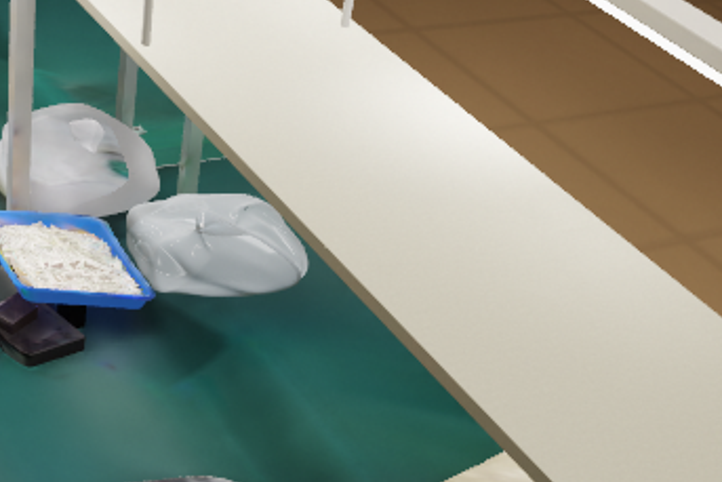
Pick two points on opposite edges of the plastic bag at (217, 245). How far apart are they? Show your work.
Physical size ≈ 32.2 cm
Edge pixels: (126, 245), (303, 245)
Apparent size = 303 − 126 = 177 px
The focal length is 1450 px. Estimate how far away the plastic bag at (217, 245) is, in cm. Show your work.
Depth = focal length × physical size ÷ apparent size = 1450 × 32.2 ÷ 177 = 263.8 cm
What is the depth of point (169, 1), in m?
2.187
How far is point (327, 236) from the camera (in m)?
1.680
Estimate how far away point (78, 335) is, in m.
2.364
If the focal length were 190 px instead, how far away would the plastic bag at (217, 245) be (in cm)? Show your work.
Depth = focal length × physical size ÷ apparent size = 190 × 32.2 ÷ 177 = 34.6 cm
